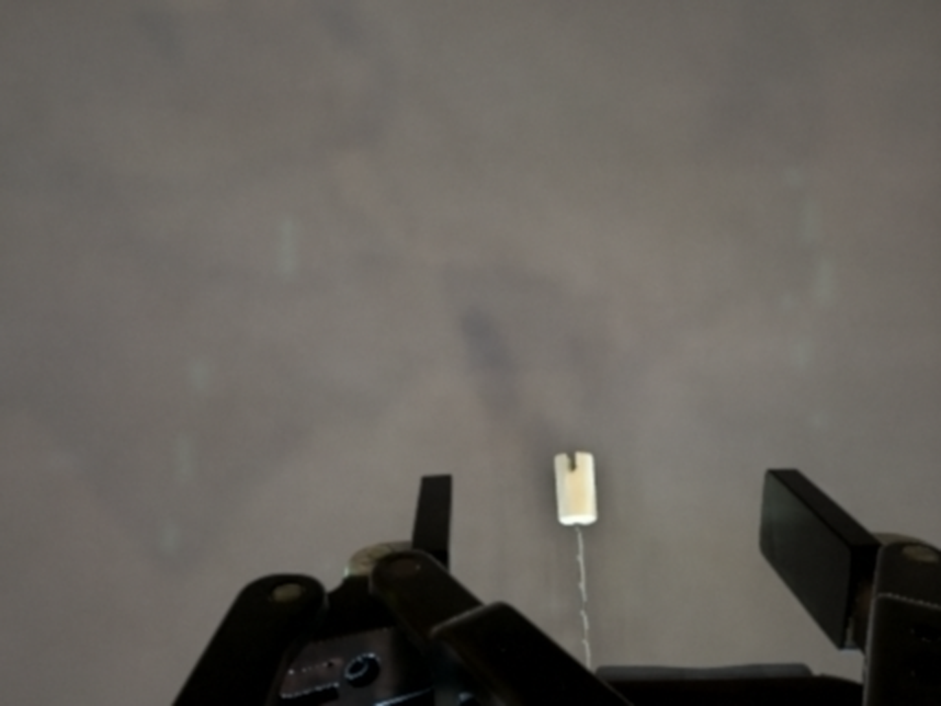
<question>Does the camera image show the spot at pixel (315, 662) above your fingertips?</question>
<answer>no</answer>
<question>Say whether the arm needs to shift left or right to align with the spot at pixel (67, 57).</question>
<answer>left</answer>
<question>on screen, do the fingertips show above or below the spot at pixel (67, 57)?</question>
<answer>below</answer>
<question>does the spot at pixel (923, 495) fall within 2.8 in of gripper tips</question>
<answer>no</answer>
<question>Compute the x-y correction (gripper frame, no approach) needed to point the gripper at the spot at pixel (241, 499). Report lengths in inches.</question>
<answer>4.6 in left, 1.6 in down</answer>
